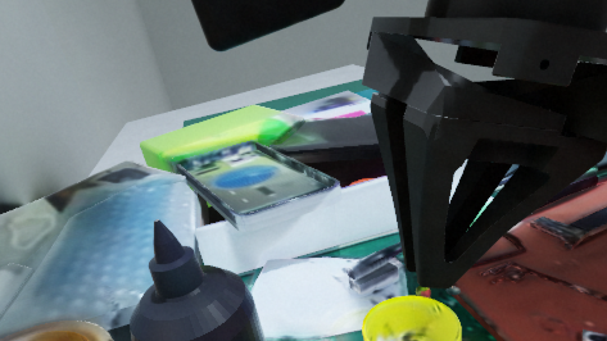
- The spot at 372,310 vs the green box at 188,142: is the first one farther from the camera? Return JSON.
- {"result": false}
- The phone housing at 254,186 vs the spot at 465,4: is the first one farther from the camera? Return JSON.
- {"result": true}
- The spot at 571,63 vs the spot at 170,204: is the first one farther from the camera? Return JSON.
- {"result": false}
- The spot at 241,199 vs the spot at 485,82: is the first one farther from the camera? Return JSON.
- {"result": true}
